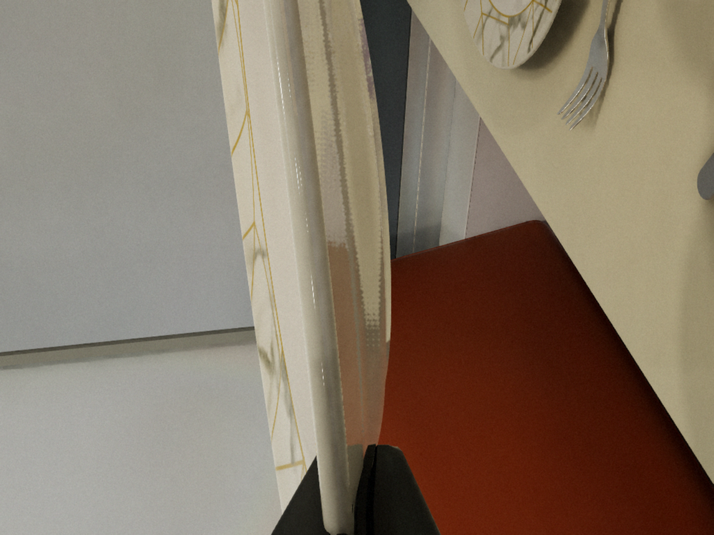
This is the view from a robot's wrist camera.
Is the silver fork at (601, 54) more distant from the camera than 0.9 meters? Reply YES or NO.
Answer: NO.
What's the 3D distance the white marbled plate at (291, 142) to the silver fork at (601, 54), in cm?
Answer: It's about 44.9 centimeters.
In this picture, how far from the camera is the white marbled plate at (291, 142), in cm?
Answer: Around 6.4 centimeters.
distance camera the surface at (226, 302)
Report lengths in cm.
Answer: The surface at (226, 302) sits about 118.4 centimeters away.
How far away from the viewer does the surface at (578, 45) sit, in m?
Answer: Around 0.504 meters.
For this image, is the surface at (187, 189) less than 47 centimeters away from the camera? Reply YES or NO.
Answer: NO.
